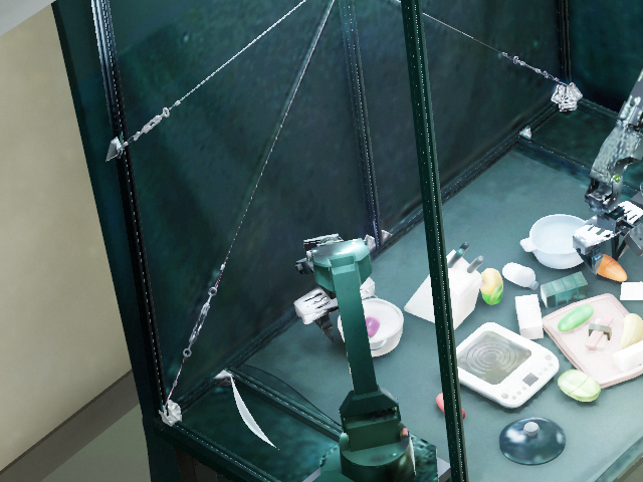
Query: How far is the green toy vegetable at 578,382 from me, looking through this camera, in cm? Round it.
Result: In this image, the depth of the green toy vegetable at 578,382 is roughly 429 centimetres.
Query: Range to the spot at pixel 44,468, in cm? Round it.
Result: The distance from the camera to the spot at pixel 44,468 is 536 centimetres.
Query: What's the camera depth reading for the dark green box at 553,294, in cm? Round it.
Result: In this image, the depth of the dark green box at 553,294 is roughly 446 centimetres.
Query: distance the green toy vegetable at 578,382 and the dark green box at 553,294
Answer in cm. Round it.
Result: A string stretched from the green toy vegetable at 578,382 to the dark green box at 553,294 would measure 24 centimetres.
